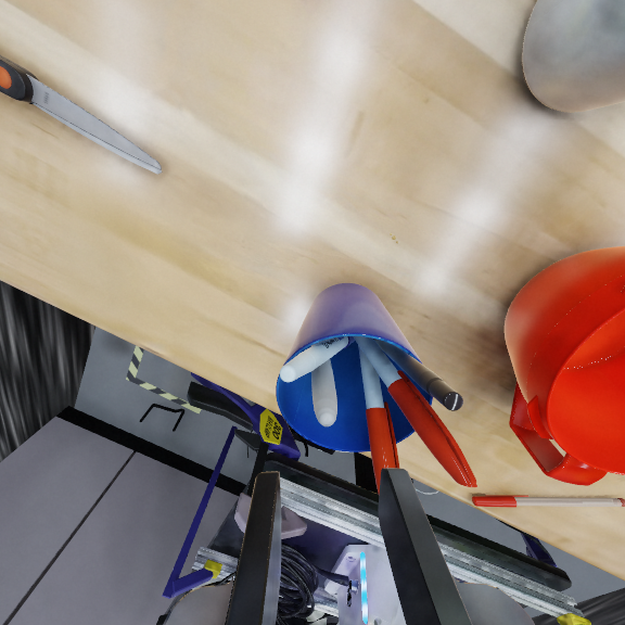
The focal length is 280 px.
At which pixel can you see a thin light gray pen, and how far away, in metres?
(306, 357), 0.116 metres

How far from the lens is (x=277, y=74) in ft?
0.54

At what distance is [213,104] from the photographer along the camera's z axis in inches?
6.81

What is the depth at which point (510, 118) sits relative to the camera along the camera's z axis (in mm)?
166

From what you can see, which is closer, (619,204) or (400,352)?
(400,352)

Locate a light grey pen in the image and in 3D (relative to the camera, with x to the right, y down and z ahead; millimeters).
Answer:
[323,372], at (5, 29, 133)

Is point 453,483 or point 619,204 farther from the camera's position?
point 453,483

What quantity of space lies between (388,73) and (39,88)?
0.707 feet

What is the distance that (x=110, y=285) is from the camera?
0.24 meters

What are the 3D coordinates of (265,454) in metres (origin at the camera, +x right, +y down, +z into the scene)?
(-0.072, 0.214, 0.418)

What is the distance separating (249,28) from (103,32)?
89 mm

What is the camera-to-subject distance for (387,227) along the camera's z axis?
0.651ft

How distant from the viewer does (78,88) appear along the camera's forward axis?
17.4 centimetres

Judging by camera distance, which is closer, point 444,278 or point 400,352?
point 400,352

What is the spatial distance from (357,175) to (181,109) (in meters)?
0.12

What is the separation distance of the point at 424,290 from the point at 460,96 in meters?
0.12

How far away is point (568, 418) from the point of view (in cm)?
20.3

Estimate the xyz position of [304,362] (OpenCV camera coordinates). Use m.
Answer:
(-0.003, 0.020, 0.111)

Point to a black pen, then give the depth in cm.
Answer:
[450, 403], 8.1 cm

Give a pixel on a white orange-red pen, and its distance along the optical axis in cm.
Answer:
(391, 375), 15.6 cm

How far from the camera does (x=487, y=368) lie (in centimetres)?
24.4
